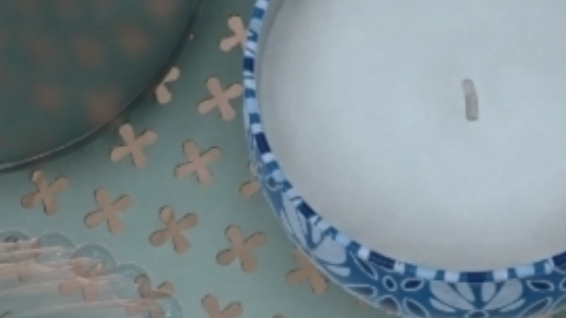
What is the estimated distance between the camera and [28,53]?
0.509 ft

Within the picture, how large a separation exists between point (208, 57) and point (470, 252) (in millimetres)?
64

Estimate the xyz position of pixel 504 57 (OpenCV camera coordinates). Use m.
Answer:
(0.029, -0.014, 0.152)

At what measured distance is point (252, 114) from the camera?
145 millimetres

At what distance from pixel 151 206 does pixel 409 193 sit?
2.00 inches

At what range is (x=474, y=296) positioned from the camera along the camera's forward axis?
14.0 centimetres

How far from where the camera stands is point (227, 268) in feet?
0.584

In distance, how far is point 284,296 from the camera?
0.575ft

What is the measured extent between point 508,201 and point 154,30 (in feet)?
0.207

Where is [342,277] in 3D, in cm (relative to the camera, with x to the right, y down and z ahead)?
(0.8, 1.5, 14.9)

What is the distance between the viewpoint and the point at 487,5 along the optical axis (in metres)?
0.154

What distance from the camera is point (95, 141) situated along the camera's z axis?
0.188 metres

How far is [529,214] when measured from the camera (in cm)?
14.5
